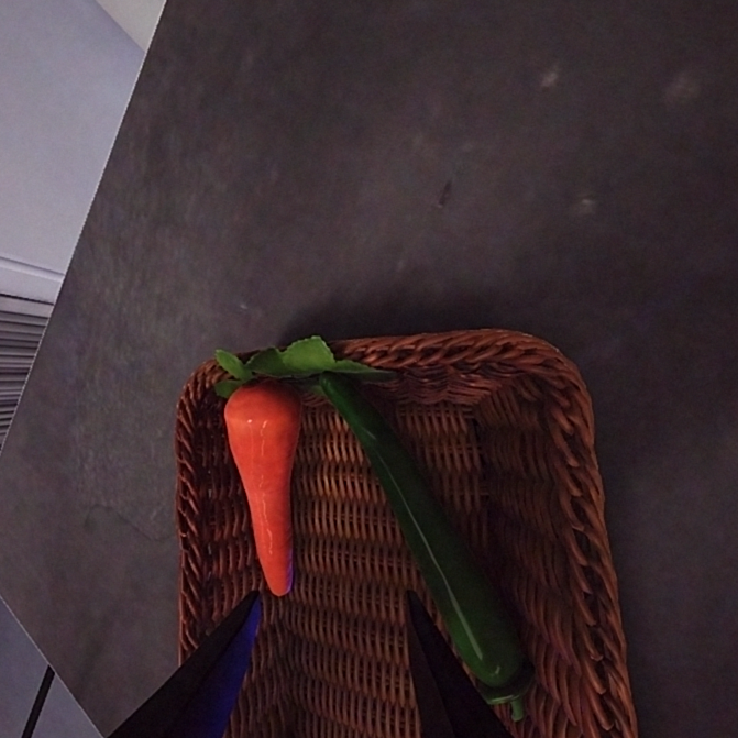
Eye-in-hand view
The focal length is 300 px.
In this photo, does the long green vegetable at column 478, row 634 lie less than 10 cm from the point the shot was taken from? No
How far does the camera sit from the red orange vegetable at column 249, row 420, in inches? 6 in, roughly.
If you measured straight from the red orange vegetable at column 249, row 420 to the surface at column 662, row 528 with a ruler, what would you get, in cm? That's roughly 21 cm.
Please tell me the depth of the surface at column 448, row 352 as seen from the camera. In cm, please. Somewhere near 13 cm.
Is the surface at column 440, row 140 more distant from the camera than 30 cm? No
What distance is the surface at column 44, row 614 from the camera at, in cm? About 29 cm.
